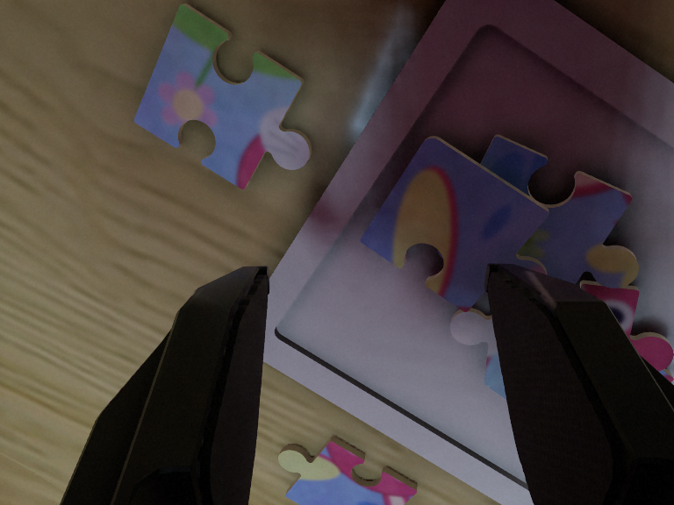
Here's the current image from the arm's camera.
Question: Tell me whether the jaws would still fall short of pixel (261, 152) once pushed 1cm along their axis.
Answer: yes

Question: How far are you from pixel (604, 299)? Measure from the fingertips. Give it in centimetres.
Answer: Pixel (604, 299) is 5cm away.

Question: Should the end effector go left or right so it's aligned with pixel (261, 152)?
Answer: Left.

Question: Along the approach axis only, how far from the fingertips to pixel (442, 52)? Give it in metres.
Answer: About 0.03m, forward only.

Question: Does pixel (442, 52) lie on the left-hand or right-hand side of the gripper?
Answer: Right!

